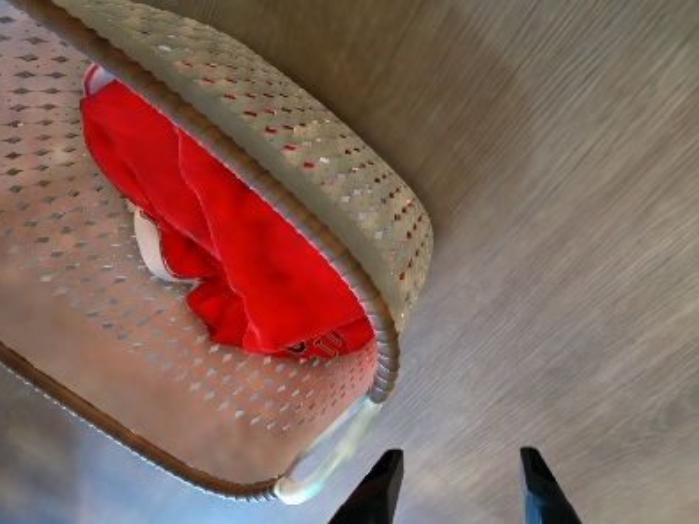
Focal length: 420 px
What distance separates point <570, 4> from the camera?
22.0 centimeters

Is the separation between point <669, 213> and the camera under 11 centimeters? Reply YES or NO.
NO

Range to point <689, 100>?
20.5 centimeters

